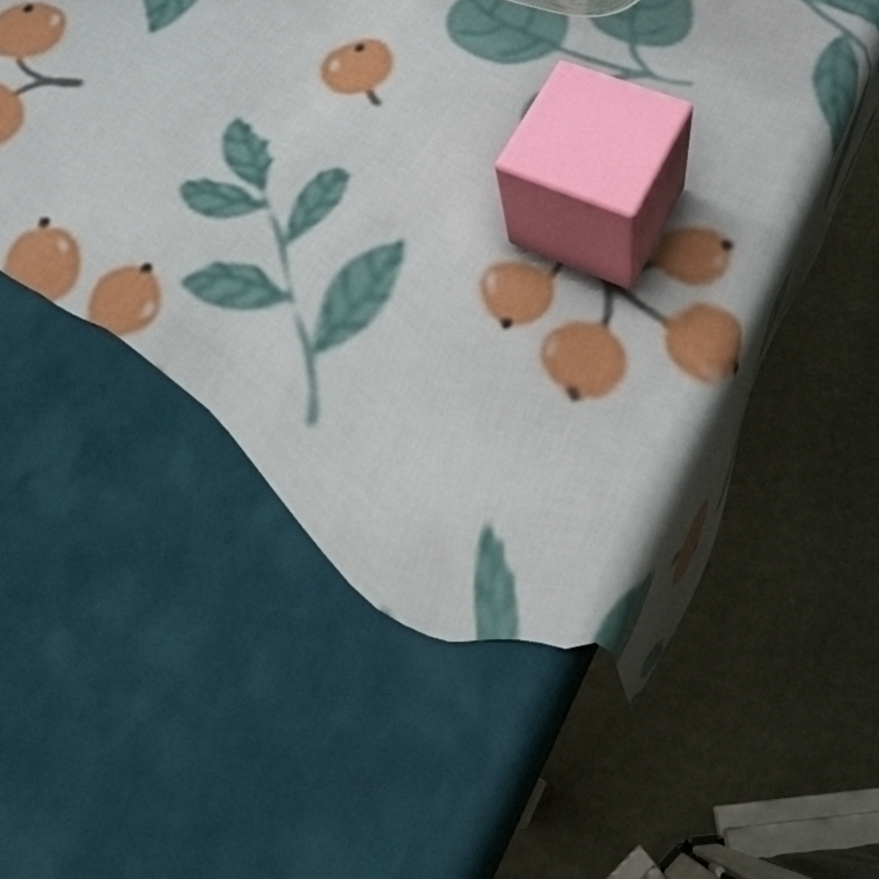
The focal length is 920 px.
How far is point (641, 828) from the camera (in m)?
0.80
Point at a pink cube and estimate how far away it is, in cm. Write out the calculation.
Position in the image: (578, 134)
Opposite edges: (556, 261), (626, 81)
Apparent span = √((626 - 556)² + (261 - 81)²) = 193 px
Actual span ≈ 4.5 cm
Distance from the camera = focal length · actual span / apparent span = 920 · 4.5 / 193 = 21.5 cm
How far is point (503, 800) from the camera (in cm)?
17.6
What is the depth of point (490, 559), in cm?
19.3
